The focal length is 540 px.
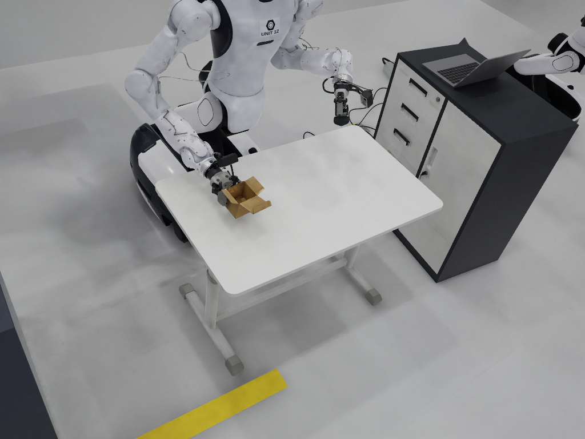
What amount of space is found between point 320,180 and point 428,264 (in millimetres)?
933

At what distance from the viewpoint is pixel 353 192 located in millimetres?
2173

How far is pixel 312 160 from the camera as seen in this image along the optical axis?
2279 millimetres

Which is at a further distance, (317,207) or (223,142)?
(223,142)

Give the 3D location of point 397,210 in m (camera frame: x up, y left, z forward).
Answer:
(0.037, -0.413, 2.139)

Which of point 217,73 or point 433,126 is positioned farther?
point 433,126

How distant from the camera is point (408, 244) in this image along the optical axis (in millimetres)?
2918

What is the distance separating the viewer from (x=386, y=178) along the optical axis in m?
2.269

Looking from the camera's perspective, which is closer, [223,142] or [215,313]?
[215,313]

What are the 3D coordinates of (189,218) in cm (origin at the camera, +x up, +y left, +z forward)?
(0.5, 36.9, 194.2)

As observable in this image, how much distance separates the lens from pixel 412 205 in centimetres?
217.2

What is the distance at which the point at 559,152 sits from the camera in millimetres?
2438

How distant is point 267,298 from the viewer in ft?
8.166

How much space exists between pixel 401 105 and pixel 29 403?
203.2 cm

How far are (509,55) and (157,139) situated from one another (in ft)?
5.531

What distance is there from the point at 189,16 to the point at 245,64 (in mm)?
316

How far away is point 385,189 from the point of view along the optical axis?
7.276 feet
